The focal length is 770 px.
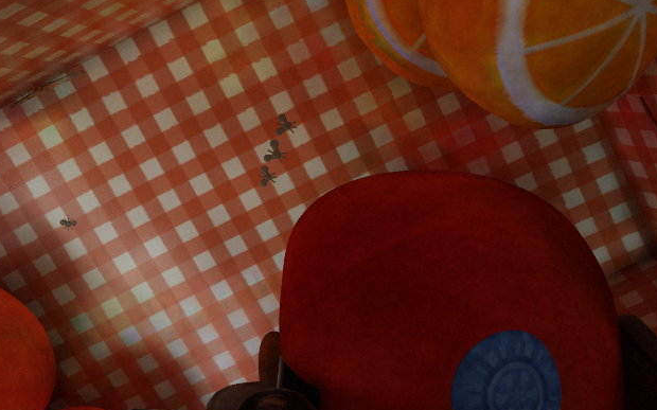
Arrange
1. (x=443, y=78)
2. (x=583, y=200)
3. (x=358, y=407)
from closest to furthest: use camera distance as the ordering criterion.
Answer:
(x=358, y=407) → (x=443, y=78) → (x=583, y=200)

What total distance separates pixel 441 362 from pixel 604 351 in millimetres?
36

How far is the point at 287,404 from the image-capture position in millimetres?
119

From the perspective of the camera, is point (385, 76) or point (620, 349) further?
point (385, 76)

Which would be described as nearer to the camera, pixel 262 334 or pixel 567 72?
pixel 567 72

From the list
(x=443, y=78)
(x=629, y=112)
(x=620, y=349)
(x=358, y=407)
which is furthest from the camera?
(x=629, y=112)

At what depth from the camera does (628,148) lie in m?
0.217

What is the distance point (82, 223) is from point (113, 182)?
0.016 m

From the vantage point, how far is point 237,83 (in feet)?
0.713

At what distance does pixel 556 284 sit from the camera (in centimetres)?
13.7

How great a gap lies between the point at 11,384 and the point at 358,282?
113 mm

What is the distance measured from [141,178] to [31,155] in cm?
3.2

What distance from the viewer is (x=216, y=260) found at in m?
0.232

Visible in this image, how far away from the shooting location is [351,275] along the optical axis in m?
0.131

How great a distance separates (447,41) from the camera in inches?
5.61

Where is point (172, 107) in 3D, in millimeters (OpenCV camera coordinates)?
(-44, -28, 219)

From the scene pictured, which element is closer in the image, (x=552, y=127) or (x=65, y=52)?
(x=552, y=127)

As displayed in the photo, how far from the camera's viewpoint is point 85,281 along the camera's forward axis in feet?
0.761

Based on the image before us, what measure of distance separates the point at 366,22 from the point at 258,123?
0.053 m

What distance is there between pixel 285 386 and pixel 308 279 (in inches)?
0.74

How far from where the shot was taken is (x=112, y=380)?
0.241 m

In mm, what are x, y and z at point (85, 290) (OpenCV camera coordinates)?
(-73, 26, 233)

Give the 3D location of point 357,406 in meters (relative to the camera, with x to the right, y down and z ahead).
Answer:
(0.005, 0.033, 0.127)
